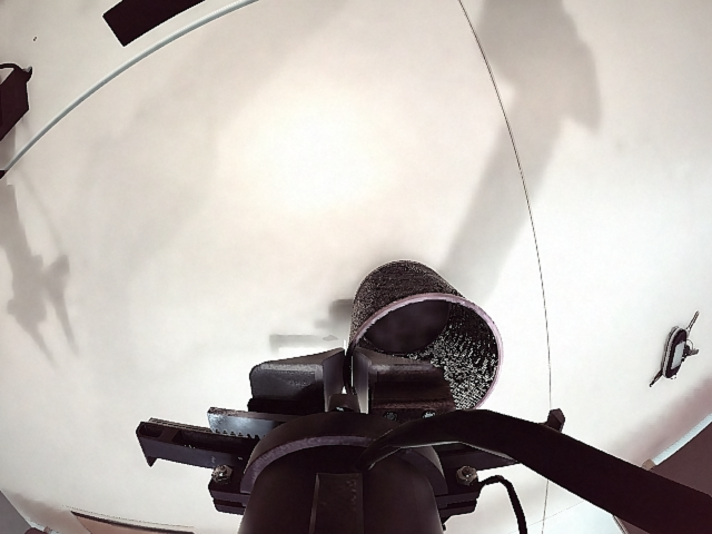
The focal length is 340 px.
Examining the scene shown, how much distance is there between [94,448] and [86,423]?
5.1 cm

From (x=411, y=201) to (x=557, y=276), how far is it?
0.493 feet

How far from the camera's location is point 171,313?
27.2 centimetres

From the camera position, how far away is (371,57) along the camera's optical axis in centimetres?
22.3

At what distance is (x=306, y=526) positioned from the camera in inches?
2.08

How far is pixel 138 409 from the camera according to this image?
0.301 meters

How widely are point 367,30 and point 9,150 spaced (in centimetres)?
43.6

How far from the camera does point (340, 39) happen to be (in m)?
0.220

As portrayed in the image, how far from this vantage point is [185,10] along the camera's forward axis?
213mm

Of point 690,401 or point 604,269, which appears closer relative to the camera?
point 604,269

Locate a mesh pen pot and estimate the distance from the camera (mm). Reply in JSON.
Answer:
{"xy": [412, 310], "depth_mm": 266}

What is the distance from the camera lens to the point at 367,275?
0.862 ft

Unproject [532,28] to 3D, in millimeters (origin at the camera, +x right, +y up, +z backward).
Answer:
(153, 207, -212)

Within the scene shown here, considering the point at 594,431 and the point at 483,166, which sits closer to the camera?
the point at 483,166

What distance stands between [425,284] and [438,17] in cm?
21.5

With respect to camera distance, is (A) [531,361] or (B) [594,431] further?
(B) [594,431]

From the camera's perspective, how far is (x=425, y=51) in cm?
22.2

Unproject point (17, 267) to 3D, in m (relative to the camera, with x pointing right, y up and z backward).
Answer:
(-0.418, -0.001, -0.264)
